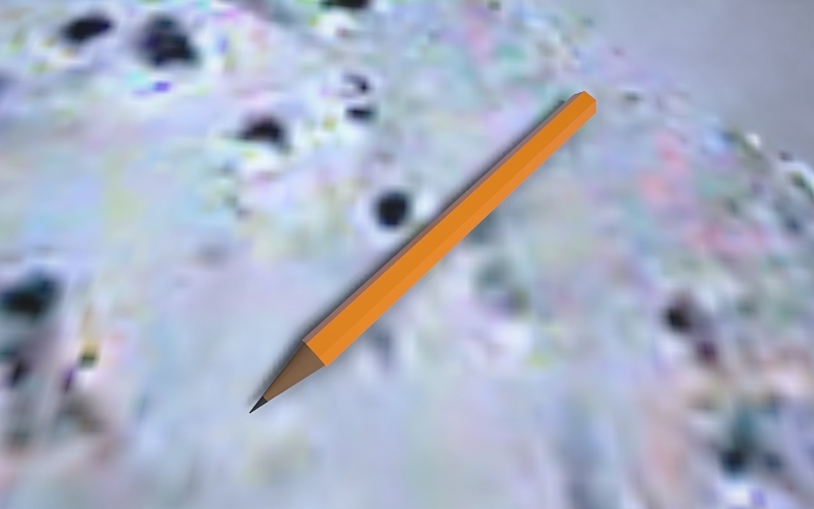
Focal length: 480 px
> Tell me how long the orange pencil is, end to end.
11 centimeters
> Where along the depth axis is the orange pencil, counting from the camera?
10 centimeters
